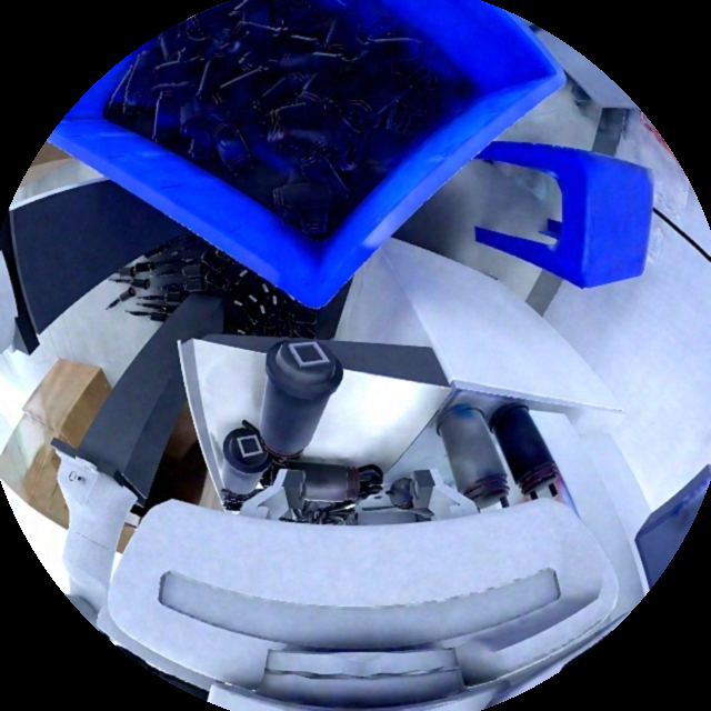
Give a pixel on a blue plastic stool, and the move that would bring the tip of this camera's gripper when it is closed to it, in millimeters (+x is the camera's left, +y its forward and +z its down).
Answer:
[616, 247], offset (-549, 171, -302)

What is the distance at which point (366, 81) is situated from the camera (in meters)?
0.21

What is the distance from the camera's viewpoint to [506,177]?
0.63 meters

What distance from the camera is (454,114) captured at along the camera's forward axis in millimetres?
264

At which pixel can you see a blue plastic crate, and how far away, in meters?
[370,226], 0.252 meters

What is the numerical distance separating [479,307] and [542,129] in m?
0.85

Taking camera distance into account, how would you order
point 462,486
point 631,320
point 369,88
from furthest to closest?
point 631,320 > point 369,88 > point 462,486

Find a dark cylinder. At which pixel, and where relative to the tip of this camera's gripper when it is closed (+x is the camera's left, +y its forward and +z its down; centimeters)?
(317, 376), offset (2.2, -1.0, -6.3)

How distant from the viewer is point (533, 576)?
0.05 m

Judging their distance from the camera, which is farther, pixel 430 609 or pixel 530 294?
pixel 530 294

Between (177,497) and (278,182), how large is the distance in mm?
736

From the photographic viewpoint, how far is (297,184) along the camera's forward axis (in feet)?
1.01

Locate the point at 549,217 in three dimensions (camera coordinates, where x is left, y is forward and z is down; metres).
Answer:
(-0.751, 0.707, -0.536)

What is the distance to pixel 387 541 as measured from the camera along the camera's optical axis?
3.17 inches

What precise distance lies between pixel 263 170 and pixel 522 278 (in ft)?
3.28

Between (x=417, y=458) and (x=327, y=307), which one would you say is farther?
(x=327, y=307)

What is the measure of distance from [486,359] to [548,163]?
478 millimetres

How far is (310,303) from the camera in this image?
0.28 m

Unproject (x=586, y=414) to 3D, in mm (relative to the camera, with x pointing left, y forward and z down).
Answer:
(-342, 271, 88)

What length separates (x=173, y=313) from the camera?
0.70m
